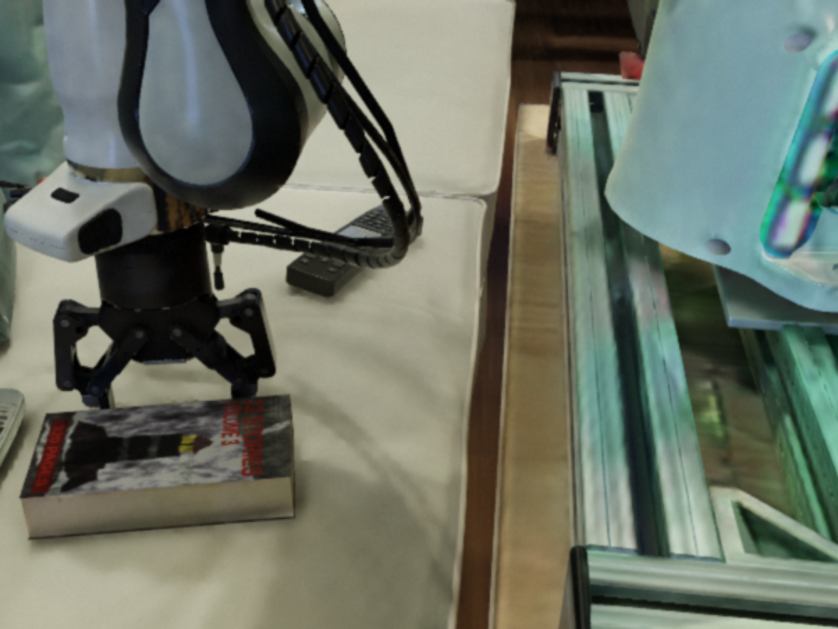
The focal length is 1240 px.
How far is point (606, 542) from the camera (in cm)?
33.6
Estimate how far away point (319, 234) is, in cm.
87.5
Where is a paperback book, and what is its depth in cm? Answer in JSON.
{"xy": [191, 451], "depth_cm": 81.6}
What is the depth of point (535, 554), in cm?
39.8
